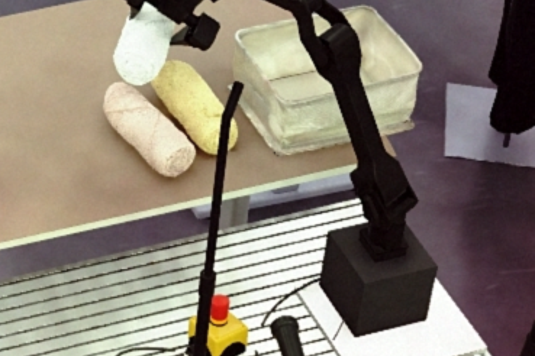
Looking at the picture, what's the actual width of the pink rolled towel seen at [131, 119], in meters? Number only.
0.08
